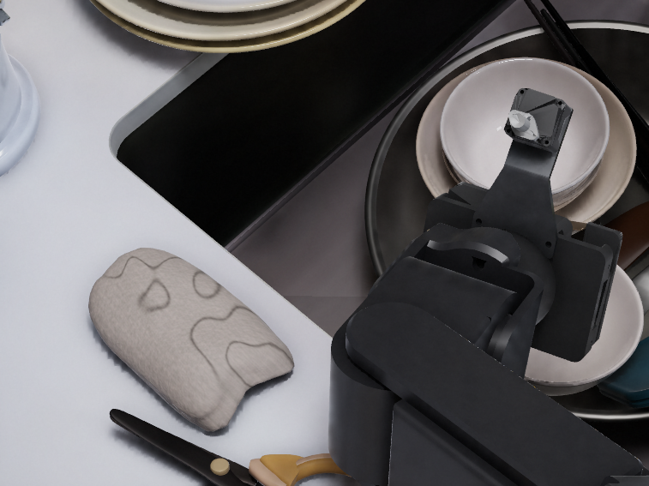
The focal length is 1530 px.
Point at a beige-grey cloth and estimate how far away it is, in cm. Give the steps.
Pixel: (206, 382)
Opposite edges: (143, 379), (227, 290)
Apparent span = sqrt((227 - 143)^2 + (379 - 290)^2) = 122 px
Physical span ≈ 6.5 cm
Depth = focal length * physical span / apparent span = 1530 * 6.5 / 122 = 81.5 cm
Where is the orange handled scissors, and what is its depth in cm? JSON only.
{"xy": [279, 471], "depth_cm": 76.5}
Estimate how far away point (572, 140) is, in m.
1.06
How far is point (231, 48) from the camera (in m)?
0.89
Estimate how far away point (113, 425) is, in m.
0.80
